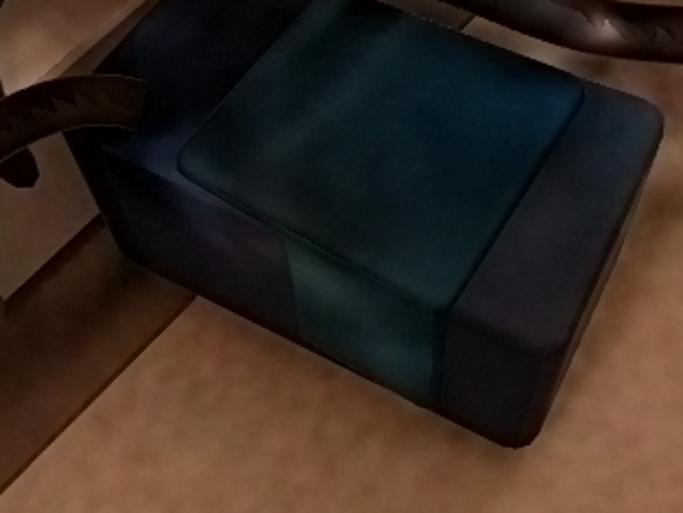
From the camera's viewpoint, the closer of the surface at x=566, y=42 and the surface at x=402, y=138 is the surface at x=402, y=138.
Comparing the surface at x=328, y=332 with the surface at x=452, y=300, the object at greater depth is the surface at x=328, y=332.
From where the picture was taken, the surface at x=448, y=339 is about 25.6 centimetres away.
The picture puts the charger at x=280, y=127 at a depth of 26.8 centimetres.
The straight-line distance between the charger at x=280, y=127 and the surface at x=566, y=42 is 11.6 centimetres.
